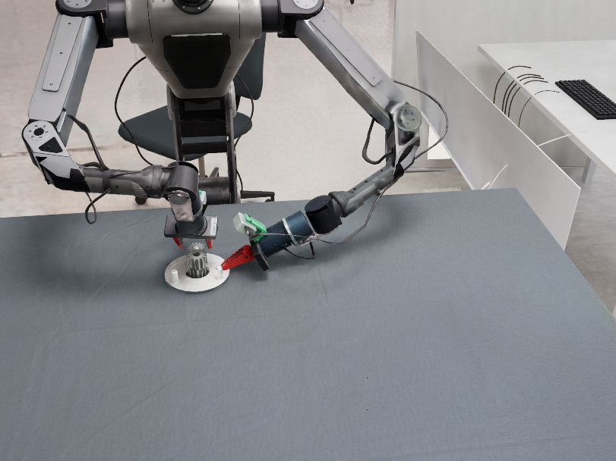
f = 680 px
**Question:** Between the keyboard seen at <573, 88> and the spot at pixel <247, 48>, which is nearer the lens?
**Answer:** That would be the spot at pixel <247, 48>.

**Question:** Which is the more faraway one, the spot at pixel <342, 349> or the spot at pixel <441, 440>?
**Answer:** I think the spot at pixel <342, 349>.

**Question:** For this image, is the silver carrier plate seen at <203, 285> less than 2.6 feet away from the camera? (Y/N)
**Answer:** N

